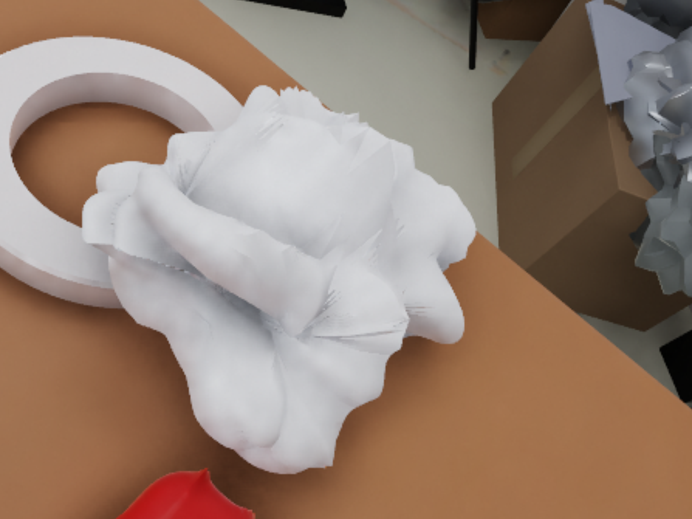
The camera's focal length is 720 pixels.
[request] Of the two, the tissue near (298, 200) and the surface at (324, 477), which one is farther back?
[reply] the surface at (324, 477)
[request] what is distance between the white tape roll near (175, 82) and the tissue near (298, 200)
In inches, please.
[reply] ~3.0 in
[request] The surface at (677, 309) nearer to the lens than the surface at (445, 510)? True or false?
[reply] false
